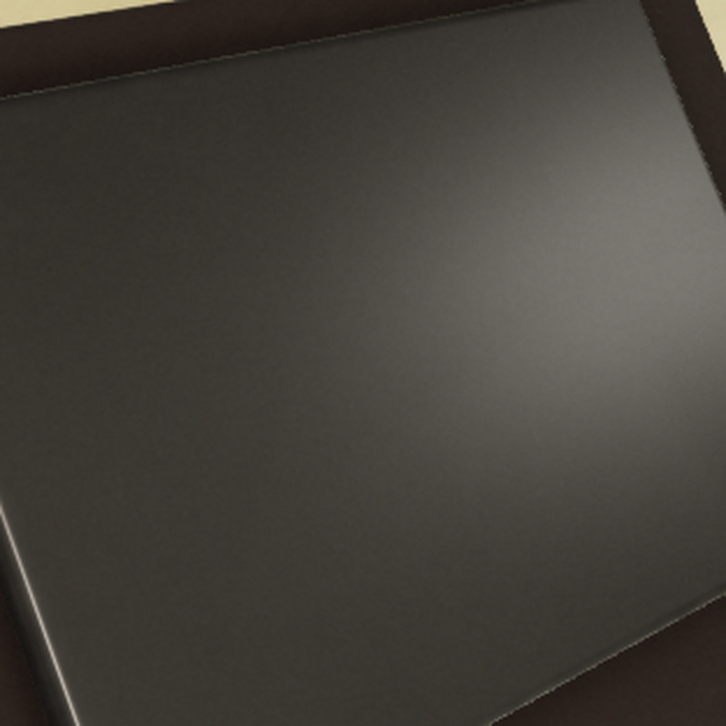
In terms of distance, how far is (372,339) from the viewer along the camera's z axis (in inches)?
18.88

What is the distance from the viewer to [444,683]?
46.2 centimetres

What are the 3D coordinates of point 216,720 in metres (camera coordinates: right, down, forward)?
(-0.043, 0.103, 0.413)

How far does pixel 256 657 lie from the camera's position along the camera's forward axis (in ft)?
1.40

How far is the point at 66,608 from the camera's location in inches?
15.52

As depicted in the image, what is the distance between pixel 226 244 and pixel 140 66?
0.239ft

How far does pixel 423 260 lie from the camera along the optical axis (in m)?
0.50

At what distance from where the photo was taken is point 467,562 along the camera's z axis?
479 mm

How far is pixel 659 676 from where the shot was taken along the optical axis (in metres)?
0.54

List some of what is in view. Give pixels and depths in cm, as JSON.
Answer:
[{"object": "laptop", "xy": [495, 446], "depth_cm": 49.8}]

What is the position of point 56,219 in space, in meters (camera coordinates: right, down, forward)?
(-0.092, -0.043, 0.422)

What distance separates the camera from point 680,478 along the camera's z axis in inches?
21.46
